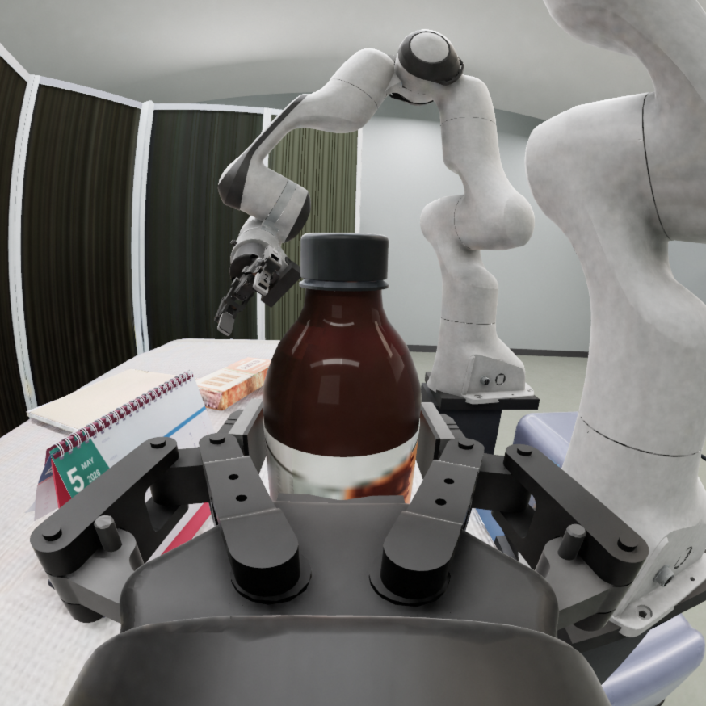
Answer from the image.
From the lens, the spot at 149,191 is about 1.4 metres away.
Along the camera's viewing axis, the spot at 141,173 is 1.3 metres out.
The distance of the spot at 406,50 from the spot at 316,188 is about 1.3 metres.
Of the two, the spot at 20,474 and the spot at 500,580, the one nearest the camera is the spot at 500,580.
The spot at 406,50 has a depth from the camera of 0.5 metres.
